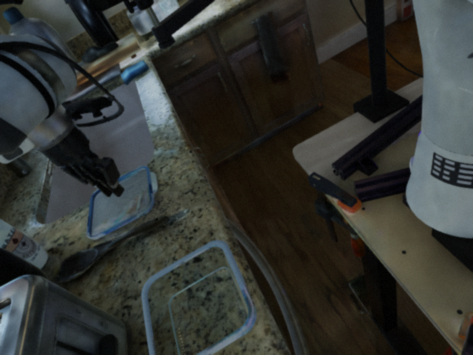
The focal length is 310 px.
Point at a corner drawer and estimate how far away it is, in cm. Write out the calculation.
Pixel: (191, 55)
Opposite edges: (178, 47), (192, 71)
Size in the image = √((192 - 178)² + (71 - 47)²) = 28 px
Real size ≈ 13.4 cm
Distance from the camera = focal length · real size / size in the image = 310 · 13.4 / 28 = 148.4 cm
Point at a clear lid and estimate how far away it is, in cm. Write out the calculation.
Pixel: (131, 201)
Opposite edges: (88, 218), (157, 182)
Size in the image = √((157 - 88)² + (218 - 182)²) = 78 px
Real size ≈ 18.8 cm
Distance from the camera = focal length · real size / size in the image = 310 · 18.8 / 78 = 74.7 cm
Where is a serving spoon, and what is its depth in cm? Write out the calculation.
Pixel: (65, 274)
Opposite edges: (58, 275), (153, 218)
Size in the image = √((153 - 58)² + (275 - 218)²) = 111 px
Real size ≈ 22.7 cm
Distance from the camera = focal length · real size / size in the image = 310 · 22.7 / 111 = 63.4 cm
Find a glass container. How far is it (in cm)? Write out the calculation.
Pixel: (211, 310)
Opposite edges: (145, 329), (245, 283)
Size in the image = √((245 - 145)² + (329 - 283)²) = 110 px
Real size ≈ 15.5 cm
Distance from the camera = focal length · real size / size in the image = 310 · 15.5 / 110 = 43.7 cm
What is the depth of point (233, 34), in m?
1.567
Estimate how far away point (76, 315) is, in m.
0.401
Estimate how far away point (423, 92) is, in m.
0.333
